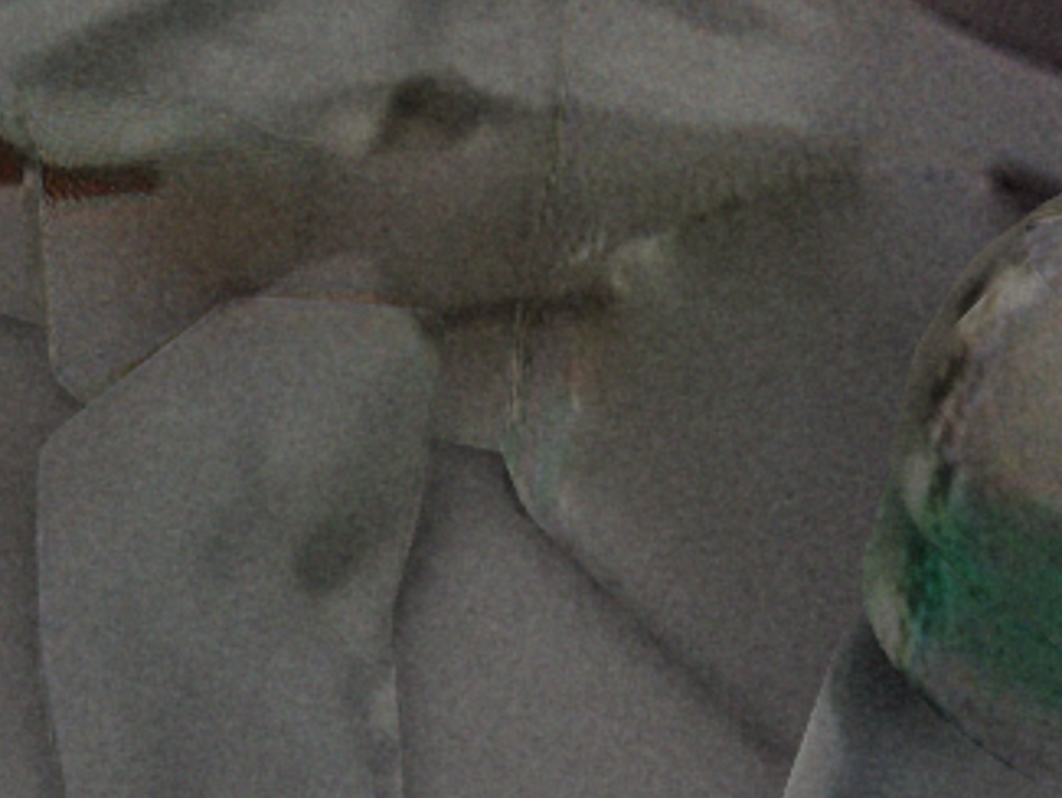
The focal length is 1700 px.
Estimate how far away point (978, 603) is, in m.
0.208
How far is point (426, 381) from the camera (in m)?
0.416
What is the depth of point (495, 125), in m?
0.431
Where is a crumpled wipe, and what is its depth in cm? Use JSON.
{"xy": [204, 757], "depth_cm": 34.2}
